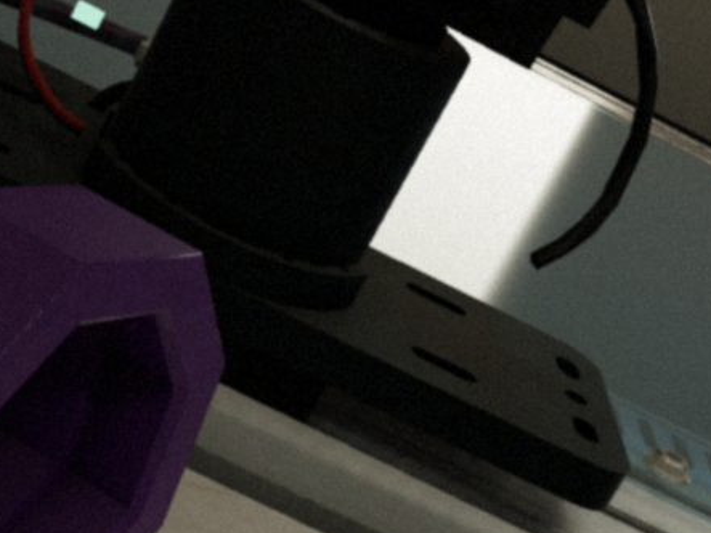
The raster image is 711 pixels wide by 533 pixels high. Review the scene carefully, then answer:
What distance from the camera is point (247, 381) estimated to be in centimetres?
39.5

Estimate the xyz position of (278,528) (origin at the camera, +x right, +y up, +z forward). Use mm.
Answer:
(-14, -48, 344)

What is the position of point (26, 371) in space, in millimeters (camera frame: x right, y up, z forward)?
(-39, -12, 224)

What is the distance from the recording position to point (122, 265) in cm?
23.1

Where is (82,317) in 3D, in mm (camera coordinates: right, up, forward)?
(-33, -6, 229)

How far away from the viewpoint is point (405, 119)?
15.09 inches

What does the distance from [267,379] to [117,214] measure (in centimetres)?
15.0

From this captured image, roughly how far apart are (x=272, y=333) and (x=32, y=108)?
8.2 centimetres

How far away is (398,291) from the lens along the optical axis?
0.433 m

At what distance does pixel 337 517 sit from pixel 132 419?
0.140m

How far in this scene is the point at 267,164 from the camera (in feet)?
1.238

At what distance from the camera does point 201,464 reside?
0.395 m

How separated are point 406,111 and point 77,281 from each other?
16.7 centimetres

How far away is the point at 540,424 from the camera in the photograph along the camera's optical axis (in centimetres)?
40.0

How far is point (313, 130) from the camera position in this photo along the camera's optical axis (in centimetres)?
37.5

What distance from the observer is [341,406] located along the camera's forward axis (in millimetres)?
411
